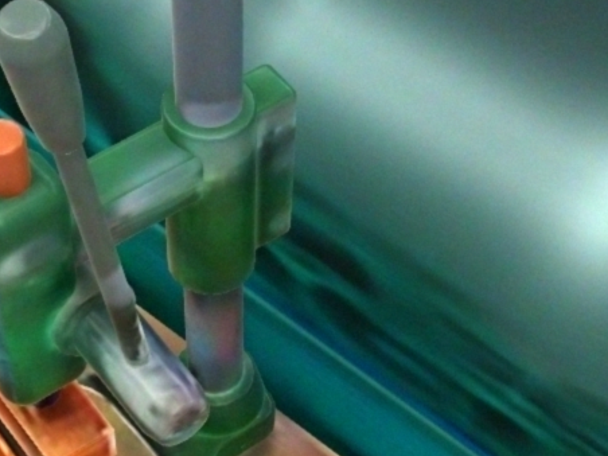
1. Who is nearer to the camera, the point at (301, 81) or the point at (51, 310)?
The point at (51, 310).
2. How much distance separates the camera from the point at (328, 252)?
That's 1.21 m.
3. Give the depth of the point at (513, 236) relative to the camera.
It's 1.23 m away.
4. Work out how far the point at (349, 178) is from the camera's viewpoint.
It's roughly 1.25 m from the lens.
5. So how far is the point at (576, 80) from the point at (443, 328)?
0.24 m or so.
6. Next, the distance between the point at (513, 236) and the point at (349, 178).
They're about 0.12 m apart.
7. Measure the point at (328, 252) to the point at (301, 81), straight line.
Best guess: 0.15 m.
8. What's the z-distance of the point at (443, 328) from the camera?
It's 1.18 m away.
